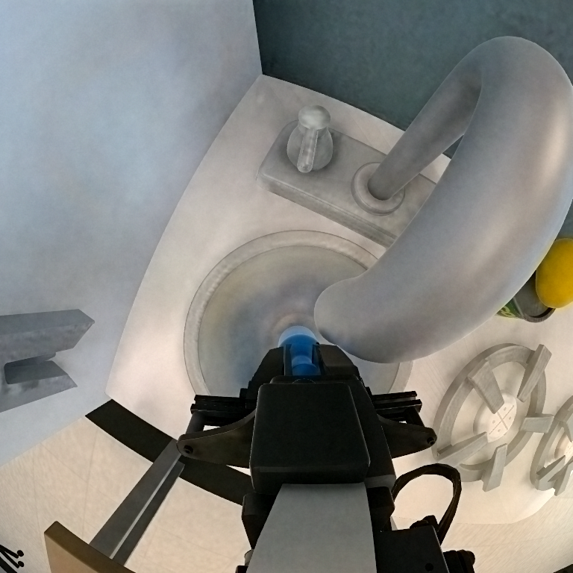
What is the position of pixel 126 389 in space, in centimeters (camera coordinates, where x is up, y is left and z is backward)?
(-8.1, 12.6, -18.6)

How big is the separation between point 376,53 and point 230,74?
0.318ft

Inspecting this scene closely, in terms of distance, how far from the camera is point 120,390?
186mm

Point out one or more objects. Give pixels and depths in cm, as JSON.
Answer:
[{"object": "spout", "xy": [432, 303], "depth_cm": 3.3}, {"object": "tap handle", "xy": [307, 142], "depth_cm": 12.5}]

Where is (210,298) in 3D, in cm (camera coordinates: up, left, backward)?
(-0.8, 5.1, -18.4)

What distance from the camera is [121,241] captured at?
0.142m

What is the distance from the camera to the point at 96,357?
0.160 m

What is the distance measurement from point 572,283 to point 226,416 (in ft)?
0.608

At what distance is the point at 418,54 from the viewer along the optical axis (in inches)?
4.33

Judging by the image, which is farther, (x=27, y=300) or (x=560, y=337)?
(x=560, y=337)

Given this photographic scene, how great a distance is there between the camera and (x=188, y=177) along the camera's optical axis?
181mm

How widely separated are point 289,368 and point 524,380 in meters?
0.202

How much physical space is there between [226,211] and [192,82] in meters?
0.090

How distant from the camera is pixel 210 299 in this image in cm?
18.5

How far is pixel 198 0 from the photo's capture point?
0.262 feet

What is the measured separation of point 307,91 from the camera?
18.6cm

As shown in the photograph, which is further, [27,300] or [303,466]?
[27,300]

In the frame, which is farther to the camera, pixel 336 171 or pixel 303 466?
pixel 336 171
